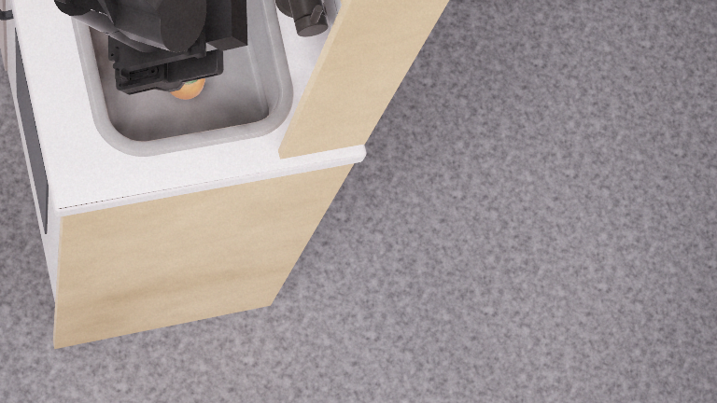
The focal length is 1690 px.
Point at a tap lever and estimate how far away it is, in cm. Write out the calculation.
Pixel: (313, 24)
Edges: (295, 27), (325, 16)
Apparent size = √((325 - 295)² + (27 - 16)²) = 32 px
Physical size ≈ 2.9 cm
Distance = focal length · physical size / apparent size = 1690 · 2.9 / 32 = 153.2 cm
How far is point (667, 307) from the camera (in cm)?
223.0
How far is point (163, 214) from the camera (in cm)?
158.9
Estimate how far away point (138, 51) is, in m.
1.450
